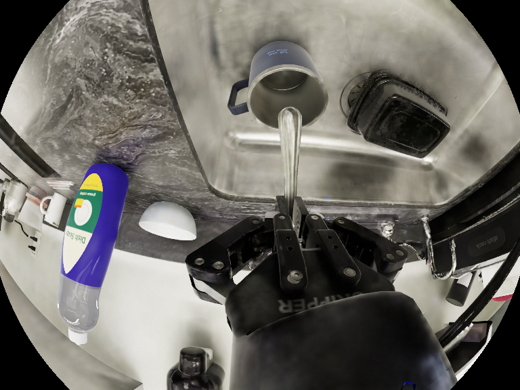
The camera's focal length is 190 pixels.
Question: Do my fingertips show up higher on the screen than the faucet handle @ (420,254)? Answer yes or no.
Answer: yes

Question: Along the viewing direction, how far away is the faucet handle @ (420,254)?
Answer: 29.9 centimetres

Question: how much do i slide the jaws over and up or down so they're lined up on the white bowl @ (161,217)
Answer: left: 18.7 centimetres and down: 6.7 centimetres

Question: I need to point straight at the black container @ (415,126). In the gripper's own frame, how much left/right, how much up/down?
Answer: right: 24.8 centimetres and up: 9.6 centimetres

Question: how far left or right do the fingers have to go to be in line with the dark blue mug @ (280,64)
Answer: left: 0.6 centimetres

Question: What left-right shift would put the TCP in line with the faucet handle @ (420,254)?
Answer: right: 33.6 centimetres

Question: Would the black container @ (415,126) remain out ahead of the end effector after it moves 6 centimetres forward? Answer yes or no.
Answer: yes

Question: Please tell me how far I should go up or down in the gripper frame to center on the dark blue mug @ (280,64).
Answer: up: 13.4 centimetres

